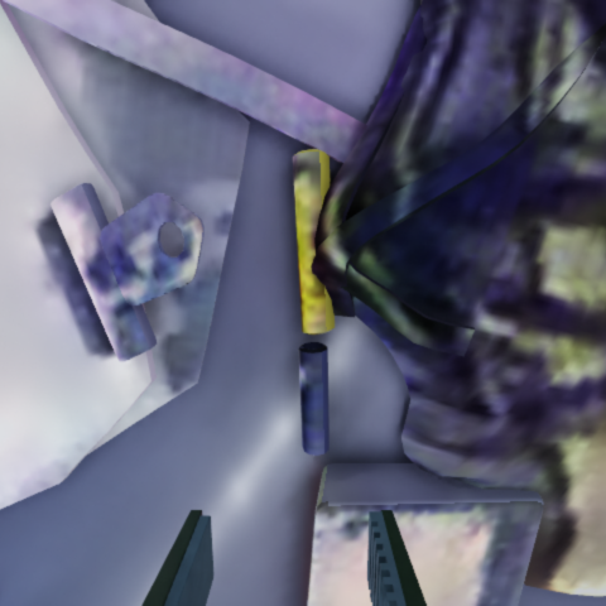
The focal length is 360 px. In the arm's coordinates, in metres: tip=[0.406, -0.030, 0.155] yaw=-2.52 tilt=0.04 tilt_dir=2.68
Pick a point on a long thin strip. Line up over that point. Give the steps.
Long thin strip: at (259, 94)
Where the gripper would land: (296, 443)
Gap right in the picture ~ -0.012 m
Gap up in the picture ~ 0.145 m
Picture right, in the arm's axes = (cos(yaw), sin(yaw)) = (cos(-2.52), sin(-2.52)) = (-0.813, -0.582)
Picture up, in the arm's axes = (-sin(yaw), cos(yaw)) = (0.582, -0.813)
Move = gap right * picture right + gap up * picture up = -0.012 * (-0.813, -0.582) + 0.145 * (0.582, -0.813) = (0.094, -0.111) m
Goal = tip + move = (0.406, -0.030) + (0.094, -0.111) = (0.500, -0.141) m
Distance to move = sqrt(0.094**2 + (-0.111)**2) = 0.145 m
Lined up before moving (within 0.02 m)? 0.145 >= 0.02, so no
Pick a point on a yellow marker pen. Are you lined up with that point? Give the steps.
Yellow marker pen: at (313, 187)
Where the gripper would land: (296, 443)
Gap right in the picture ~ 0.008 m
Gap up in the picture ~ 0.112 m
Picture right, in the arm's axes = (cos(yaw), sin(yaw)) = (cos(-2.52), sin(-2.52)) = (-0.813, -0.582)
Picture up, in the arm's axes = (-sin(yaw), cos(yaw)) = (0.582, -0.813)
Move = gap right * picture right + gap up * picture up = 0.008 * (-0.813, -0.582) + 0.112 * (0.582, -0.813) = (0.059, -0.096) m
Goal = tip + move = (0.406, -0.030) + (0.059, -0.096) = (0.465, -0.126) m
Distance to move = sqrt(0.059**2 + (-0.096)**2) = 0.113 m
Lined up (within 0.02 m)? 0.113 >= 0.02, so no
